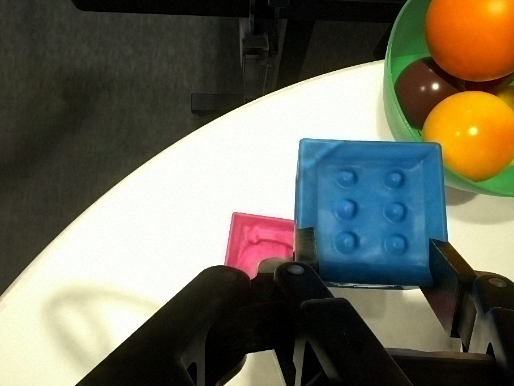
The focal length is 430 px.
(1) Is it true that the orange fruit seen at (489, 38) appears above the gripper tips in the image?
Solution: Yes.
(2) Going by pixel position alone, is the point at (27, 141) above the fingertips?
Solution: Yes.
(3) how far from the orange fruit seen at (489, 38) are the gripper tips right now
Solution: That's about 149 millimeters.
